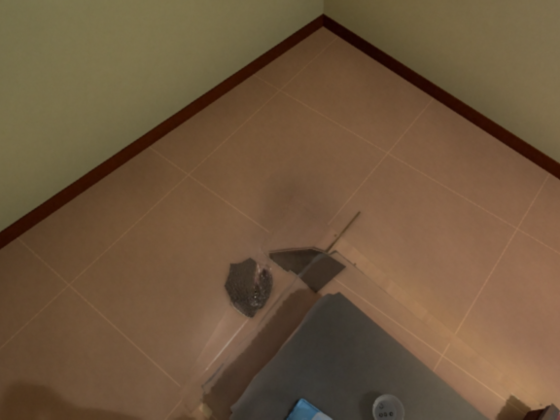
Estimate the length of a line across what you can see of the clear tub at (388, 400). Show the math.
Actual size ≈ 11.7 cm
Opposite edges: (372, 406), (403, 406)
Size in the image = 403 - 372 = 31 px
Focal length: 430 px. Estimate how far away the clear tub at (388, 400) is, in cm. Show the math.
Depth = focal length × actual size / size in the image = 430 × 11.7 / 31 = 162.3 cm
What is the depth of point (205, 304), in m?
2.026
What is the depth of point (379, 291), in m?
2.067
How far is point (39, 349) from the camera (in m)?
1.919
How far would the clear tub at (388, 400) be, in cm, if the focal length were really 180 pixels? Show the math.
Depth = focal length × actual size / size in the image = 180 × 11.7 / 31 = 67.9 cm
